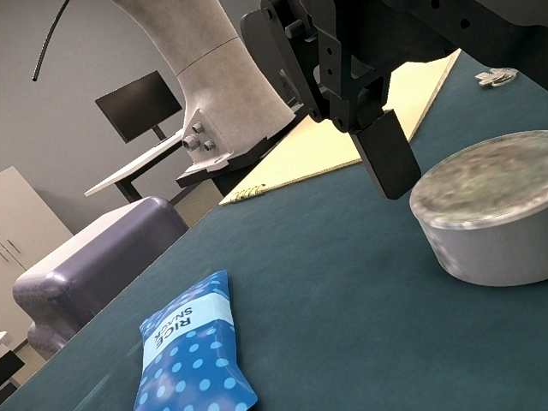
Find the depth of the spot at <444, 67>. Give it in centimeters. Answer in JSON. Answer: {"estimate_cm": 39.4}
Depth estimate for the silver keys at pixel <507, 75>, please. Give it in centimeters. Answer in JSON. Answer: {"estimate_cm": 28.2}
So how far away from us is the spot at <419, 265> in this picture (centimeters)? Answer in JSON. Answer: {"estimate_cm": 16.1}
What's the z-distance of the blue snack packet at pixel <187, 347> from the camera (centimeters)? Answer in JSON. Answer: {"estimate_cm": 17.3}
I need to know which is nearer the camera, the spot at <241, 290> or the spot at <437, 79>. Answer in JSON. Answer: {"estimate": "spot at <241, 290>"}
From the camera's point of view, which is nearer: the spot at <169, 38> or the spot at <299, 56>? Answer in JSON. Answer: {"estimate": "spot at <299, 56>"}
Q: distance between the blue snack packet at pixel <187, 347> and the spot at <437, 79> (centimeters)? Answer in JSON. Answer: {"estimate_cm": 33.5}
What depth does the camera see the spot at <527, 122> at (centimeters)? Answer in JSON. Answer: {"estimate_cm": 21.4}
